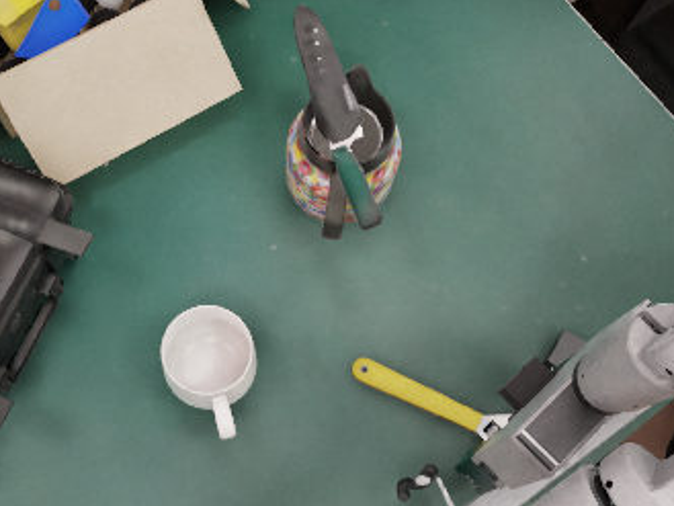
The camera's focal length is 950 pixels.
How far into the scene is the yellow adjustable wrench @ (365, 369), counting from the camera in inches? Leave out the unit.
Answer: 38.6
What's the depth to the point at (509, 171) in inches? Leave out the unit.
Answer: 42.2
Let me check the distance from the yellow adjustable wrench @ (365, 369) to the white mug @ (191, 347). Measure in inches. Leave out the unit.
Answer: 7.1
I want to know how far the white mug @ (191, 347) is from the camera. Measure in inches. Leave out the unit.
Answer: 38.3
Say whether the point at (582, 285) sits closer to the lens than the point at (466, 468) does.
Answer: no
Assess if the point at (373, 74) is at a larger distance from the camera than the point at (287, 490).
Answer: yes
